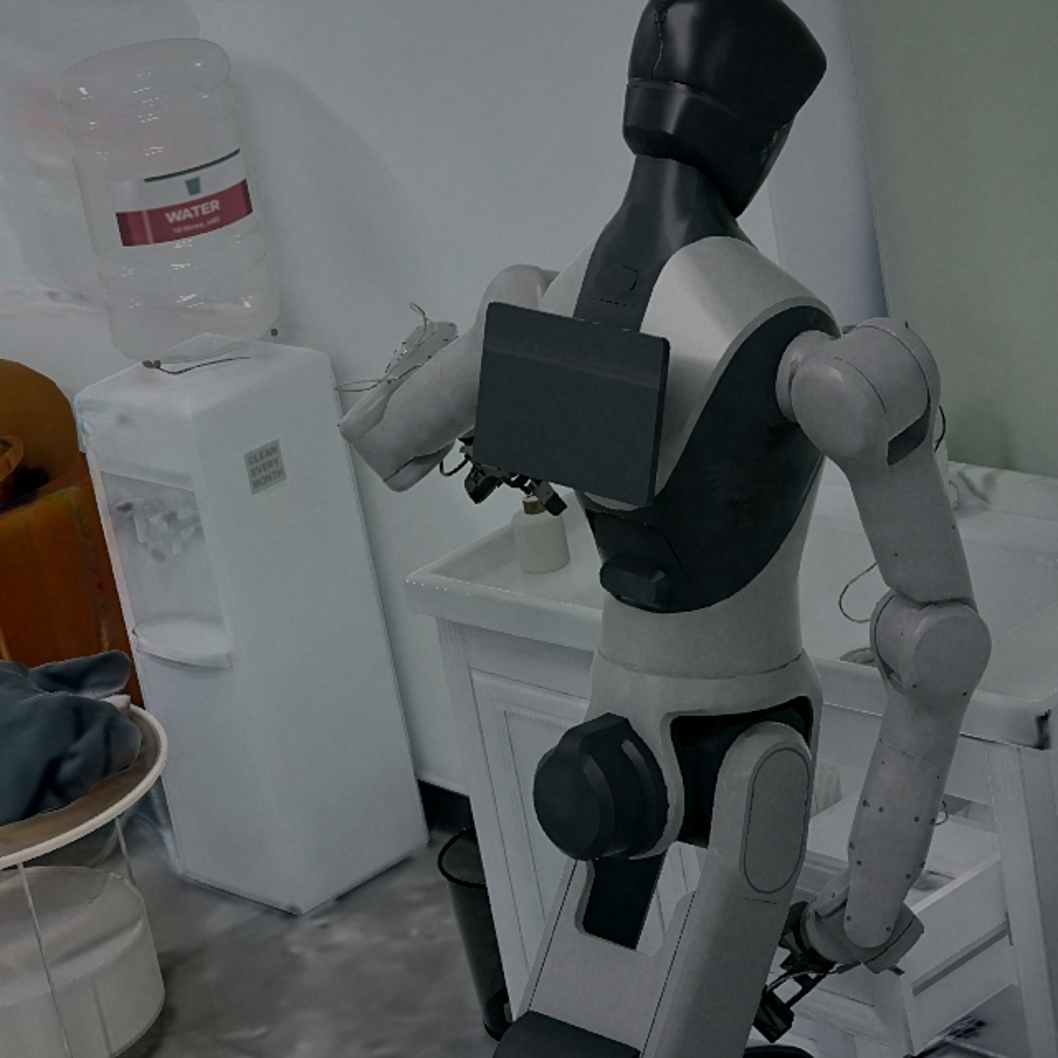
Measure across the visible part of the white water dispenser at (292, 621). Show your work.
Physical size ≈ 40.6 cm
Edge pixels: (133, 659), (380, 601)
Size in pixels = sqrt((380 - 133)^2 + (659 - 601)^2) = 254 px
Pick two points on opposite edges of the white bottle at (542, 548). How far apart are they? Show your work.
Physical size ≈ 7.8 cm
Edge pixels: (536, 514), (547, 573)
Size in pixels = sqrt((547 - 536)^2 + (573 - 514)^2) = 60 px
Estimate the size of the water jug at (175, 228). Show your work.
Physical size ≈ 49.6 cm
Edge pixels: (135, 44), (206, 365)
Size in pixels = sqrt((206 - 135)^2 + (365 - 44)^2) = 329 px
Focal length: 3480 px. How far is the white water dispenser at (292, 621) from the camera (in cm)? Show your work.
Distance from the camera = focal length * physical size / size in pixels = 3480 * 40.6 / 254 = 556.3 cm
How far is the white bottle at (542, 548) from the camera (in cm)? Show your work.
Distance from the camera = focal length * physical size / size in pixels = 3480 * 7.8 / 60 = 452.4 cm
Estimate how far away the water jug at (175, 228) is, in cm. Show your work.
Distance from the camera = focal length * physical size / size in pixels = 3480 * 49.6 / 329 = 524.6 cm
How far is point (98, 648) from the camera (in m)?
5.981
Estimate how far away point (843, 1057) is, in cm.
425.4
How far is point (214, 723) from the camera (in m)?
5.437
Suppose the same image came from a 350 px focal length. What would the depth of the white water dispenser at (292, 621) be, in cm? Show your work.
Distance from the camera = focal length * physical size / size in pixels = 350 * 40.6 / 254 = 55.9 cm
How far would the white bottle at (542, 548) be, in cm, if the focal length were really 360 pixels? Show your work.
Distance from the camera = focal length * physical size / size in pixels = 360 * 7.8 / 60 = 46.8 cm
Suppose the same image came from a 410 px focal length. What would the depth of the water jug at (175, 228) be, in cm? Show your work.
Distance from the camera = focal length * physical size / size in pixels = 410 * 49.6 / 329 = 61.8 cm
